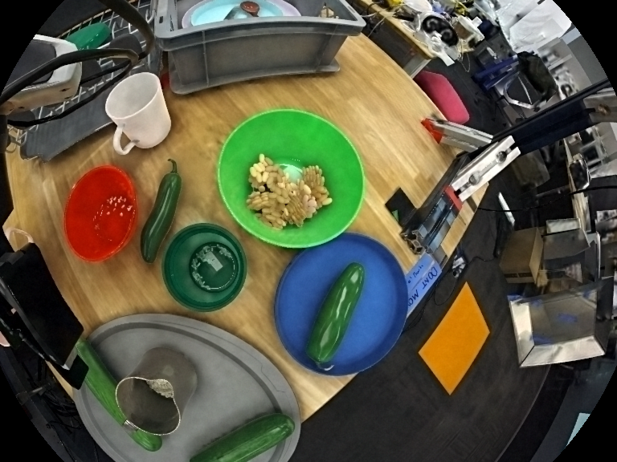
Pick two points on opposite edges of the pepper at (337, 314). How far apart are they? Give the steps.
True size ≈ 3.7 cm
Endpoints: (319, 308), (350, 319)
Size in the image = √((350 - 319)² + (319 - 308)²) = 33 px
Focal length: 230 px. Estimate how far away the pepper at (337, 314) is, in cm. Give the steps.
Depth = focal length × true size / size in the image = 230 × 3.7 / 33 = 25.8 cm
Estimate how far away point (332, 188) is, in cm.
28.5
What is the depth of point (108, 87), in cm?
7.8
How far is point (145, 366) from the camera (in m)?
0.16
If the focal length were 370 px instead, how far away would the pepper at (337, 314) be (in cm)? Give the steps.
Depth = focal length × true size / size in the image = 370 × 3.7 / 33 = 41.5 cm
